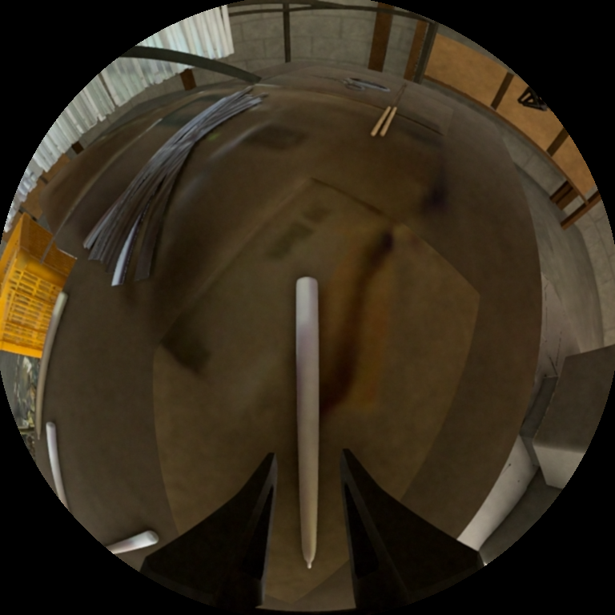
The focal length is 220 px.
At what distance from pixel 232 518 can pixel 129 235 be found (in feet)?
0.692

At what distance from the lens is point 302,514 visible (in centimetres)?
8.2

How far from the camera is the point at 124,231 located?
0.140 m

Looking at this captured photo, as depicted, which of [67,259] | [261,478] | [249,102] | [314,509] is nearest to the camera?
[261,478]

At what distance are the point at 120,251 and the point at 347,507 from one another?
23.3 cm

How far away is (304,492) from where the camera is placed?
0.279 ft

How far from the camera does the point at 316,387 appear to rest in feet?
0.339

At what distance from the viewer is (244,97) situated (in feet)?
0.732

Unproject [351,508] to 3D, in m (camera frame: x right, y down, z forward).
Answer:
(0.018, 0.083, 0.060)

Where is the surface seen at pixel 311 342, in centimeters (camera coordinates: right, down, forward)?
(0.2, 1.8, 10.8)

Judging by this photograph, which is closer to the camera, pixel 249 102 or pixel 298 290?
pixel 298 290

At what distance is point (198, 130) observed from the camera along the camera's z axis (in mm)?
183

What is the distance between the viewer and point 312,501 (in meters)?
0.083

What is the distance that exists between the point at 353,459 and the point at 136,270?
0.597ft

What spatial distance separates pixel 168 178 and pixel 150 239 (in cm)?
7.8

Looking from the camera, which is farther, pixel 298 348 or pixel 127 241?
pixel 127 241

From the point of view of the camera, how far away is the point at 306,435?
0.310 feet
